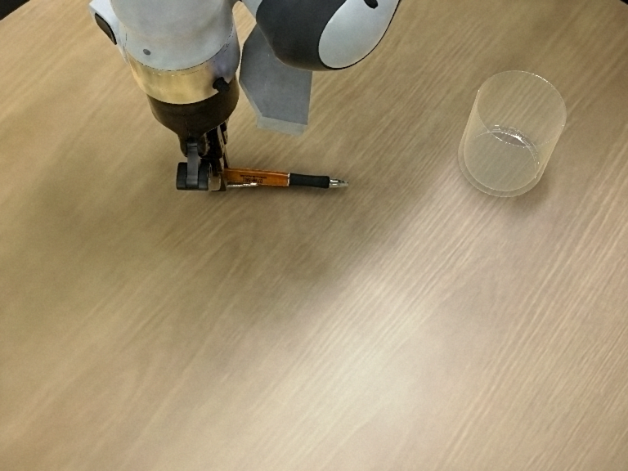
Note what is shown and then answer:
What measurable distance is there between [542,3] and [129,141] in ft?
1.429

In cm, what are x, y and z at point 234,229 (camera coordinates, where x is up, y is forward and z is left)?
(0.5, 143.4, 7.0)

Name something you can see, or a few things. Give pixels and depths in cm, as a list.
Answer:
- translucent cup (531, 123): 149.1 cm

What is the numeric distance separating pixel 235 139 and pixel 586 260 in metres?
0.335

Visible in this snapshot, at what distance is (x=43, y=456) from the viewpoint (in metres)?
1.312

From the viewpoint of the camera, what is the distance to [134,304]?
4.551 ft

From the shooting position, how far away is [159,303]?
1390 millimetres

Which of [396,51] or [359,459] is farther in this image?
[396,51]

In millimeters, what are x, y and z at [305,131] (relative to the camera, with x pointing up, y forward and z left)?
(96, 1493, 8)

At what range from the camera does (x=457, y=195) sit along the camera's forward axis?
1477 mm

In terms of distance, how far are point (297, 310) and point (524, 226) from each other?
22.7cm

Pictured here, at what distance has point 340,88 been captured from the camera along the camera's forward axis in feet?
4.988

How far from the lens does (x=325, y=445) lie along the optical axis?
1.344 m

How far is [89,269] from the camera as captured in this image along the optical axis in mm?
1399

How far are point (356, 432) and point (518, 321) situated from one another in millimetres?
182

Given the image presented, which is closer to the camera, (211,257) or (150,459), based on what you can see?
(150,459)

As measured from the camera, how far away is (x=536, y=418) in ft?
4.517

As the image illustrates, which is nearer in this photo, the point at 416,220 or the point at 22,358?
the point at 22,358
